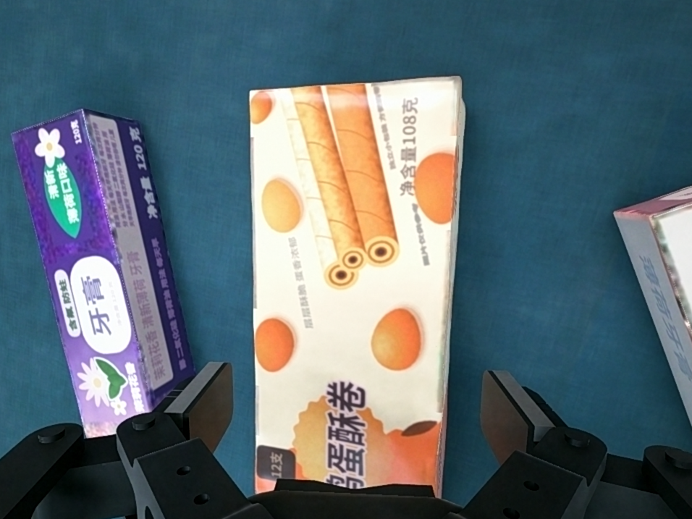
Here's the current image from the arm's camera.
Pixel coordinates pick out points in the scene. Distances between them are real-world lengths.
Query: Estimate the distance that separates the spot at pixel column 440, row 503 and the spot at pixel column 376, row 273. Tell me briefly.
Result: About 107mm.
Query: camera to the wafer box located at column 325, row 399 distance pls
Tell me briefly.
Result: Roughly 193mm from the viewpoint.
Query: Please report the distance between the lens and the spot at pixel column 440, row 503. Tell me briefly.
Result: Around 77mm.
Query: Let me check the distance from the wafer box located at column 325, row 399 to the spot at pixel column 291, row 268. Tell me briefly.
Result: approx 62mm
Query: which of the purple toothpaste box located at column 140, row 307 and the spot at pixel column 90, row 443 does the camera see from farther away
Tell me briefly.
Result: Probably the purple toothpaste box located at column 140, row 307.
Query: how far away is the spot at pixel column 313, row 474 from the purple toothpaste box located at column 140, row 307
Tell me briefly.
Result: Around 132mm.
